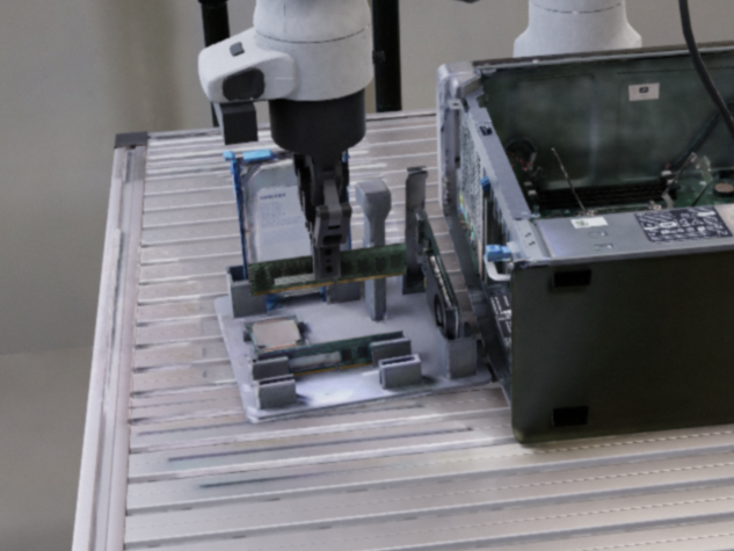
I'd like to know the distance between the circuit card seen at (422, 233) and the ram stick seen at (286, 272). Answer in metres.
Answer:
0.20 m
Camera distance of the ram stick seen at (286, 272), in metres?
Answer:
1.12 m
i need the depth for the memory module seen at (315, 363)
Answer in metres.
Answer:
1.20 m
does the spot at (310, 212) exceed 2 m in distance from the camera
Yes or no?
Answer:
no
please estimate depth for the circuit card seen at (422, 233)
Answer in metres.
Answer:
1.28 m
